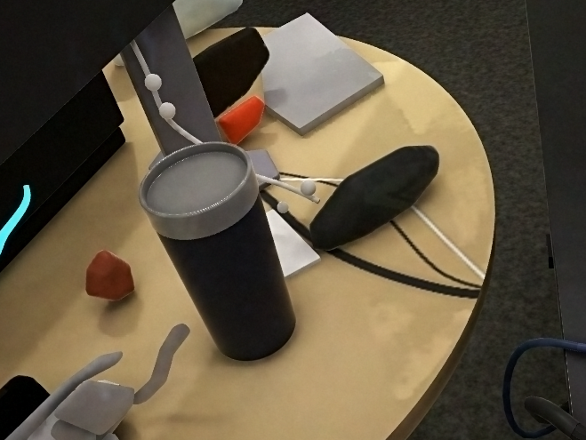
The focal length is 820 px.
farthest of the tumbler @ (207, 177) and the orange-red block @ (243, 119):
orange-red block
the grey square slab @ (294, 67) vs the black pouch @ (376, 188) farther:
grey square slab
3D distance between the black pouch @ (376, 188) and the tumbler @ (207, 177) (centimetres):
20
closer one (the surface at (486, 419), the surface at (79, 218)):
surface at (79, 218)
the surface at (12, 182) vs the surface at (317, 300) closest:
surface at (317, 300)
